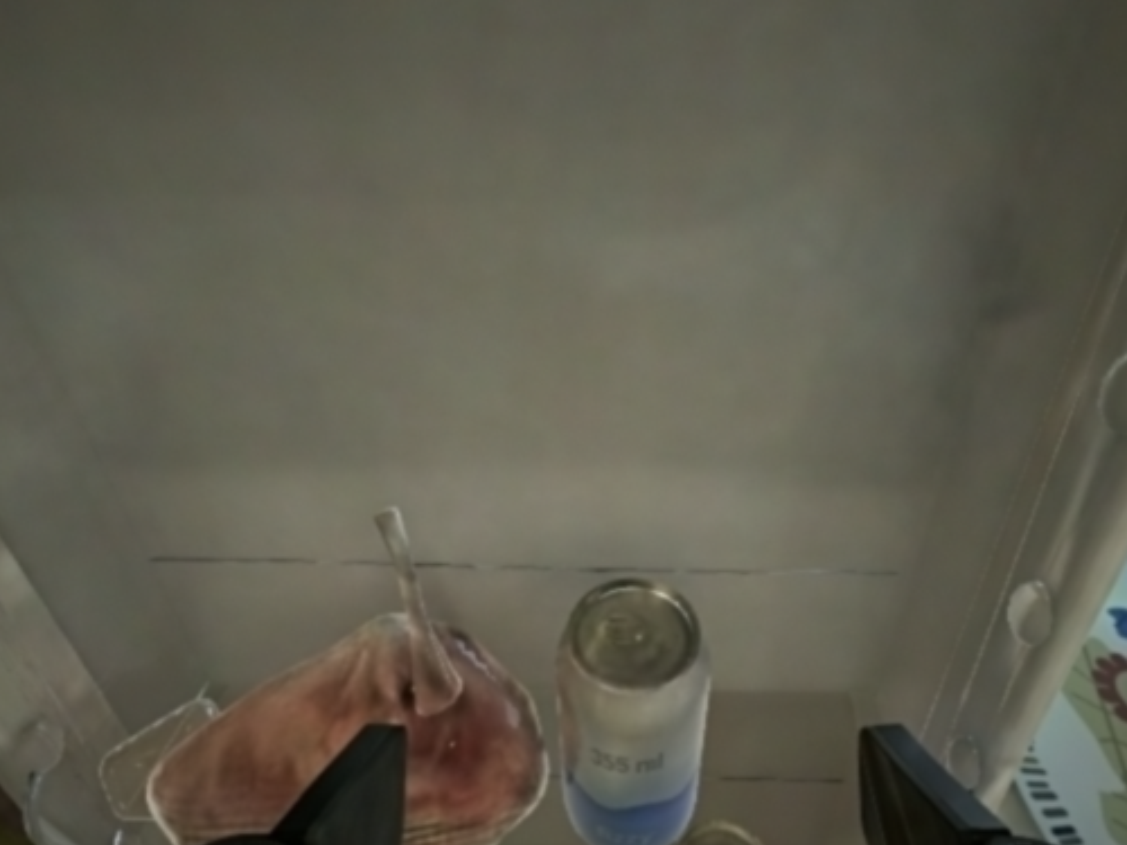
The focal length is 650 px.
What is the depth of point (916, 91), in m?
0.22
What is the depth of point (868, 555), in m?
0.32
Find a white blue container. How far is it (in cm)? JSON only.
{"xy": [611, 767], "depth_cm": 25.9}
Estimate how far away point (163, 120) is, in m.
0.22
